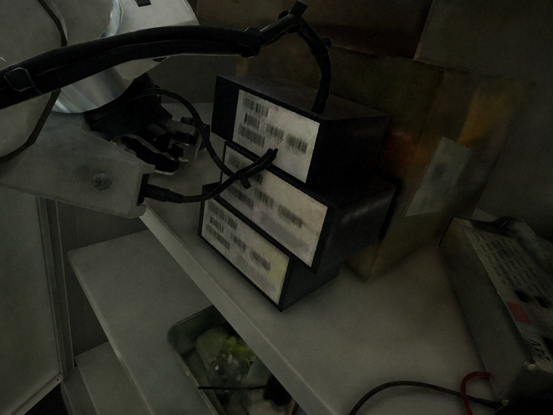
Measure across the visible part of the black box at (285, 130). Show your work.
Actual span ~ 12.9 cm
Edges: (213, 105), (375, 161)
Span in pixels = sqrt((375 - 213)**2 + (161 - 105)**2) = 171 px
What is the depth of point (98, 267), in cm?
66.7
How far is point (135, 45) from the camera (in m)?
0.091
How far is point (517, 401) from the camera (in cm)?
21.2
